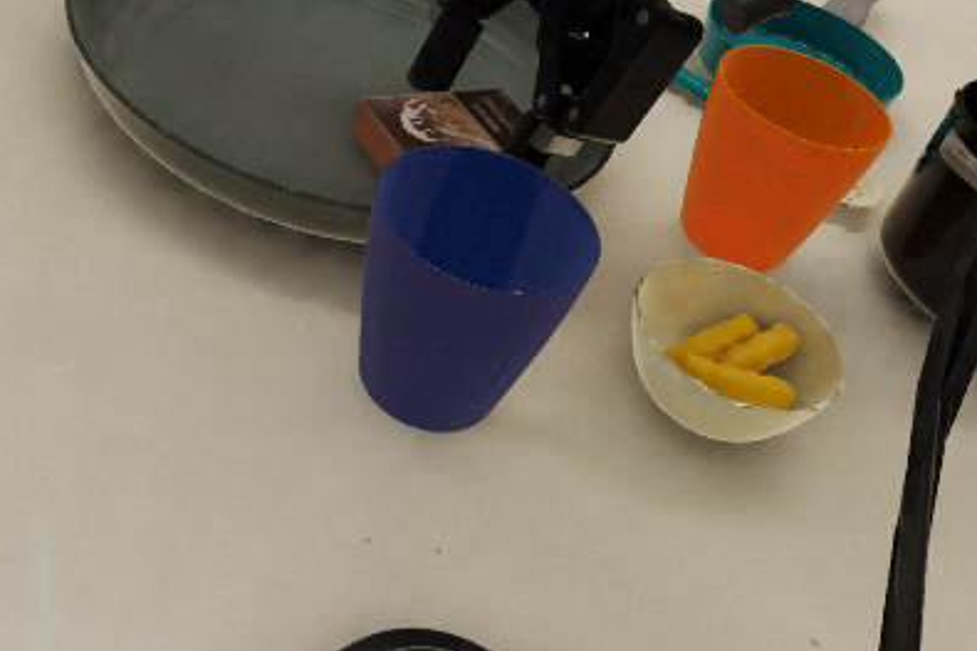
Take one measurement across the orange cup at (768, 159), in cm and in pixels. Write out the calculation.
Actual span ≈ 6.8 cm
Opposite edges: (697, 136), (853, 188)
Span in the image = √((853 - 697)² + (188 - 136)²) = 164 px
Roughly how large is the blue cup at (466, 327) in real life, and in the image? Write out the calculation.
Actual span ≈ 10.0 cm
Opposite edges: (445, 433), (501, 153)
Span in the image = √((501 - 445)² + (433 - 153)²) = 286 px
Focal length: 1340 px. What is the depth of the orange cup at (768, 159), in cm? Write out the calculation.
Distance = focal length × actual span / span in the image = 1340 × 6.8 / 164 = 55.6 cm
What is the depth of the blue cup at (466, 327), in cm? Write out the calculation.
Distance = focal length × actual span / span in the image = 1340 × 10.0 / 286 = 46.9 cm
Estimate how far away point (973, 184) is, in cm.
54.2
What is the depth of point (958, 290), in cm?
24.1
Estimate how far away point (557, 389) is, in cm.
50.7
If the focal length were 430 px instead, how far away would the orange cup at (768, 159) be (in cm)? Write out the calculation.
Distance = focal length × actual span / span in the image = 430 × 6.8 / 164 = 17.8 cm
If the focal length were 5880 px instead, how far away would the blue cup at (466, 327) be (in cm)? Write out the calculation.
Distance = focal length × actual span / span in the image = 5880 × 10.0 / 286 = 205.6 cm
